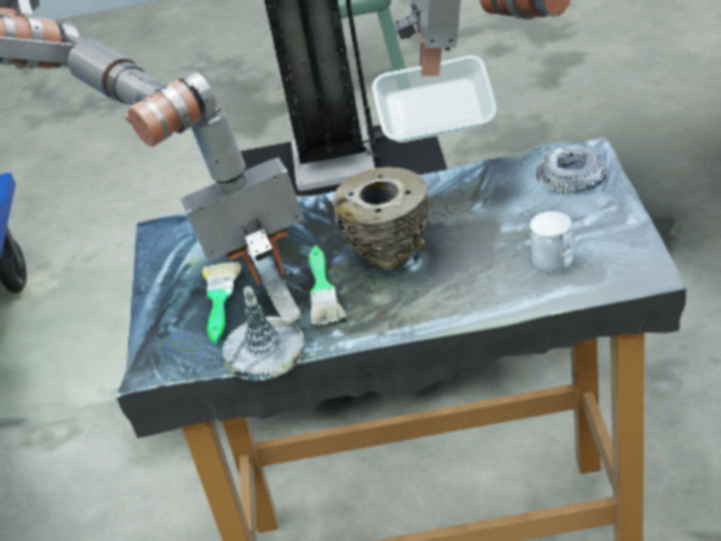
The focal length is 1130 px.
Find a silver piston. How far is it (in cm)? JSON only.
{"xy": [551, 257], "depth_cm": 156.1}
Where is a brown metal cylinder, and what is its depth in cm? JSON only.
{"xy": [382, 210], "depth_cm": 155.5}
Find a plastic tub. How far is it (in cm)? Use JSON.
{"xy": [414, 119], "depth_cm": 166.7}
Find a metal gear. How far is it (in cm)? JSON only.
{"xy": [558, 181], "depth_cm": 170.7}
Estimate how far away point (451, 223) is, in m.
1.698
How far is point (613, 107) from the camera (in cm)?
318.0
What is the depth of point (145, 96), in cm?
142.0
